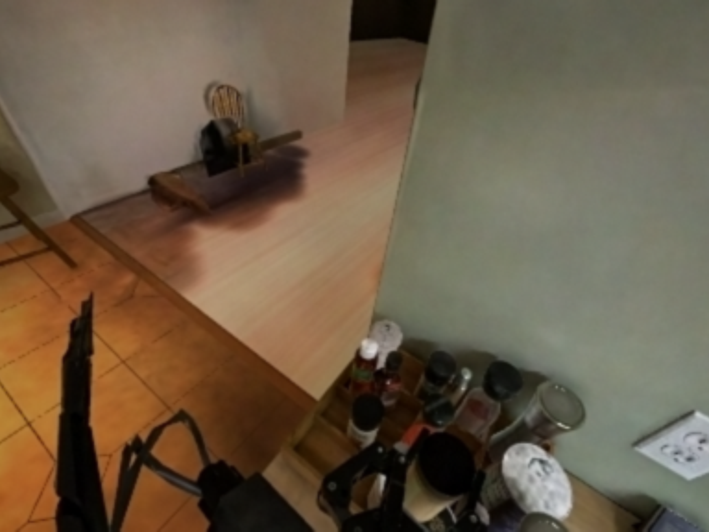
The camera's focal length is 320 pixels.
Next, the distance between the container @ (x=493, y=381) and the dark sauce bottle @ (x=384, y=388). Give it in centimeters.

about 16.8 centimeters

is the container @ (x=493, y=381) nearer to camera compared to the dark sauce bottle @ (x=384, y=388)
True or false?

true

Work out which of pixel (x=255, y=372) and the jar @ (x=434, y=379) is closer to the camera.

the jar @ (x=434, y=379)

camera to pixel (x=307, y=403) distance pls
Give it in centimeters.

about 152.0 centimeters

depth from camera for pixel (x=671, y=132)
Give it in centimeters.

about 26.3 centimeters

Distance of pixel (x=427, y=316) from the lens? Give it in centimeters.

about 55.8 centimeters

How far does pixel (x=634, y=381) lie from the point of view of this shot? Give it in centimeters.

about 39.2 centimeters

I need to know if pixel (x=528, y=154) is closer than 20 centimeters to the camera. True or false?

false

